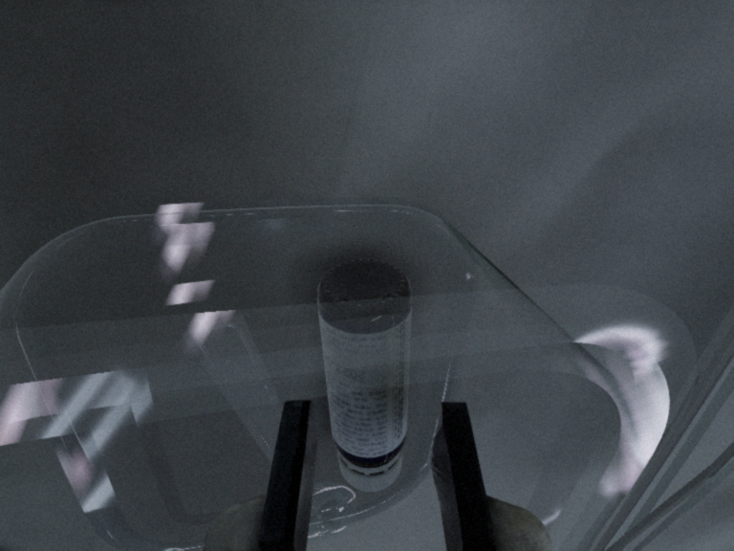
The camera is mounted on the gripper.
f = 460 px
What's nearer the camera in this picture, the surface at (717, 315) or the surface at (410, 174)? The surface at (410, 174)
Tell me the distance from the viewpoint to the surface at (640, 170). 13.6 centimeters
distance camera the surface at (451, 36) 10.1 centimeters
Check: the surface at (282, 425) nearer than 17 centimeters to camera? Yep
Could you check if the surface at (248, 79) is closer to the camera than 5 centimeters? Nope
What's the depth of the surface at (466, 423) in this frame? 11.4 centimeters
